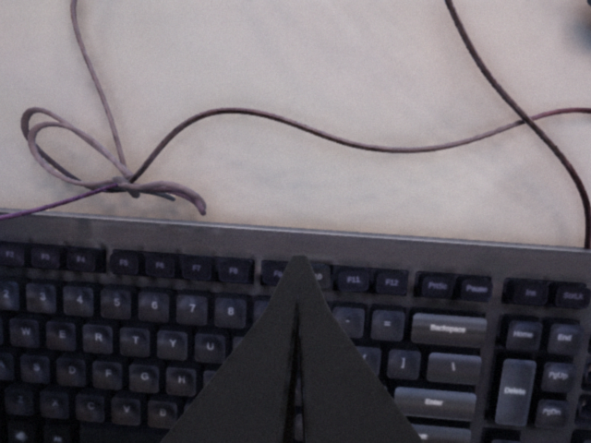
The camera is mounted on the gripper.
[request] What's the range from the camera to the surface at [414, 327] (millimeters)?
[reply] 118 mm
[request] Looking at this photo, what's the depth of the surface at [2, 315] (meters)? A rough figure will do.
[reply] 0.13 m
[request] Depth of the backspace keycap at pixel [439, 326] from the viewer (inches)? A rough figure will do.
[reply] 5 in
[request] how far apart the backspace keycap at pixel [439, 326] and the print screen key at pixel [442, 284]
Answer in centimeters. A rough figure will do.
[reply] 2 cm
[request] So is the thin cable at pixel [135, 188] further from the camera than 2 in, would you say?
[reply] Yep
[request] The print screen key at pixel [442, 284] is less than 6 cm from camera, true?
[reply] Nope
